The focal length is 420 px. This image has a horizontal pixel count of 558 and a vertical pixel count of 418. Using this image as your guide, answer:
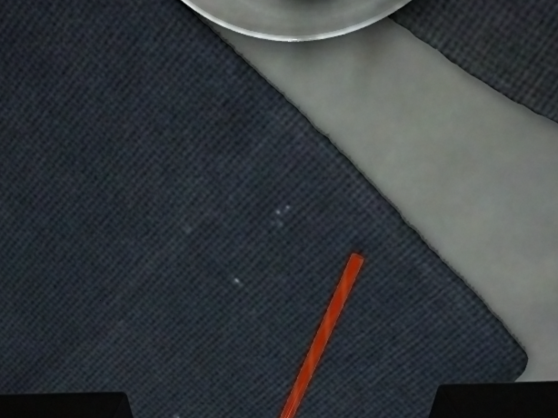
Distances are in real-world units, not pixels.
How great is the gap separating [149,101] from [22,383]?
23.3 cm

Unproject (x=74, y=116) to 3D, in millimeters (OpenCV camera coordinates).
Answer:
(-130, -59, 266)

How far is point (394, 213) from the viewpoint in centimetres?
25.5

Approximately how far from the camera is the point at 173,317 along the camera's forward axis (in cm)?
28.8

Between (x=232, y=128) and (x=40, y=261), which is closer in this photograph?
(x=232, y=128)

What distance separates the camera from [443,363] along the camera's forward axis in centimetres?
27.2

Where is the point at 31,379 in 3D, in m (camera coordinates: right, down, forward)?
(-0.184, 0.126, 0.311)

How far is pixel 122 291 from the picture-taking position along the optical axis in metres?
0.29

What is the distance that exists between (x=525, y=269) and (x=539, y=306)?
26mm

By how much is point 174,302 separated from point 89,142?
0.12 m

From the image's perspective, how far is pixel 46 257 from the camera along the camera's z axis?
0.29 metres

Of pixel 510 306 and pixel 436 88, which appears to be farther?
pixel 510 306

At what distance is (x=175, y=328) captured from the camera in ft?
0.95

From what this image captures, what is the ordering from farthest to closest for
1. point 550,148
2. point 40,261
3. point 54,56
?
1. point 40,261
2. point 54,56
3. point 550,148

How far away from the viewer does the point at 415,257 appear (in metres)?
0.26

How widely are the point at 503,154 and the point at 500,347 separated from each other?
0.401 feet

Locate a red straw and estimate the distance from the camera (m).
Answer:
(290, 406), 0.283 m

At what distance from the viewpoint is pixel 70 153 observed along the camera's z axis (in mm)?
272
